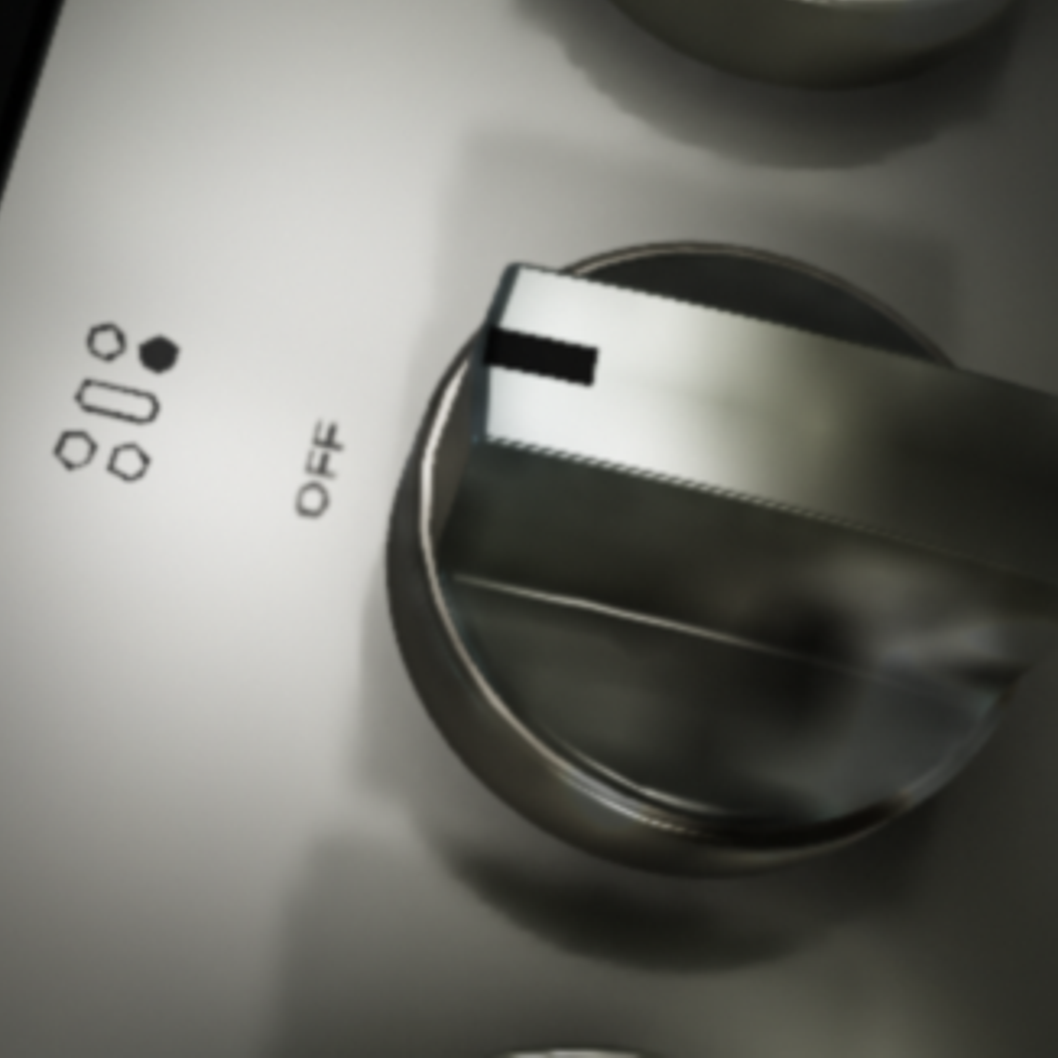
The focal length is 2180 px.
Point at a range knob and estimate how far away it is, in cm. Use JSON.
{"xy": [705, 627], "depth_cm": 16.6}
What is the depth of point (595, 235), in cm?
20.2
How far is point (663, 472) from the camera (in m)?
0.150
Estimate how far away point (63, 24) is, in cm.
20.6
